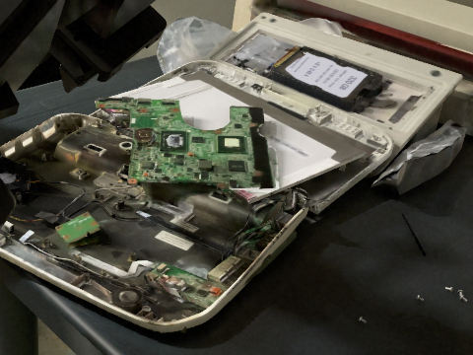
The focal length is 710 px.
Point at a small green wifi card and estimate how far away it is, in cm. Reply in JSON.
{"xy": [85, 227], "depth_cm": 58.3}
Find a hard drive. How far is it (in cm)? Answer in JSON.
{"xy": [336, 78], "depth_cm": 79.6}
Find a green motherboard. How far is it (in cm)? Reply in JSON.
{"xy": [167, 143], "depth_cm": 66.4}
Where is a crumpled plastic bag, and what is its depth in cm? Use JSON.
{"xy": [452, 136], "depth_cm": 74.6}
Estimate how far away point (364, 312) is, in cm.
52.9
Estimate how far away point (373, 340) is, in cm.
50.2
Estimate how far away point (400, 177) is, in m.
0.65
